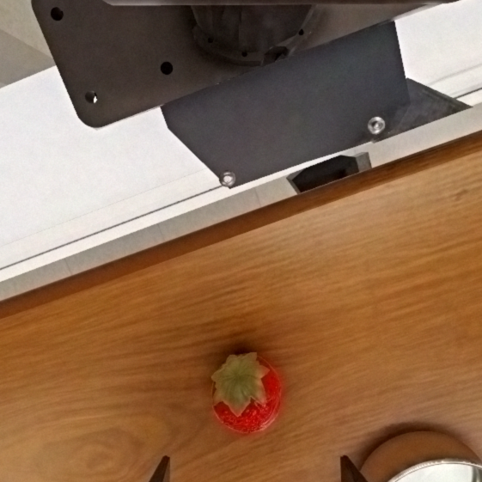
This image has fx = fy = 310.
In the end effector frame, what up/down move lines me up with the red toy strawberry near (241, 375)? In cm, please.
2.0 centimetres up relative to the gripper axis.
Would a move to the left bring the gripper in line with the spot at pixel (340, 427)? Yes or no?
No.
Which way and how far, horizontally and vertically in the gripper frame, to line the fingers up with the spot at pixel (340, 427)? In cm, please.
Go 6.4 centimetres right and 3.0 centimetres down.
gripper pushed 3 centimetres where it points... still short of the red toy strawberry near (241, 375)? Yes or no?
Yes.
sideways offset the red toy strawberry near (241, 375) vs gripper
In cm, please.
0.4 centimetres left, approximately.
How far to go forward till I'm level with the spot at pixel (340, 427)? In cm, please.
Around 8.4 centimetres forward.
